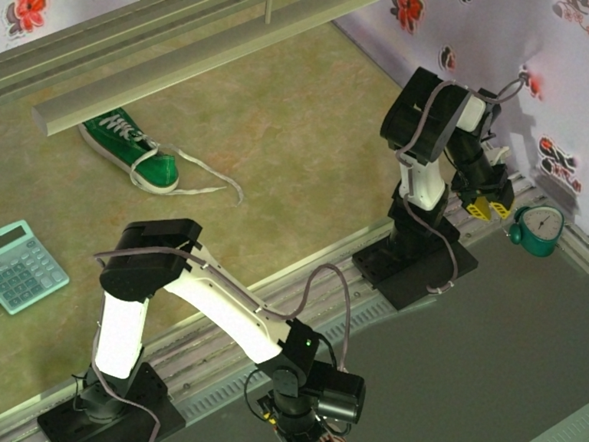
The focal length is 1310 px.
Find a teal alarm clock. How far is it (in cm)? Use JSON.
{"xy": [534, 222], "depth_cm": 233.2}
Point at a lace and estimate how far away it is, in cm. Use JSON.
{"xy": [181, 153], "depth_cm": 239.1}
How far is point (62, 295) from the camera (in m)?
2.187
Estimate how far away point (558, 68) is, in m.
2.276
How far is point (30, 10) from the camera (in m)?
2.496
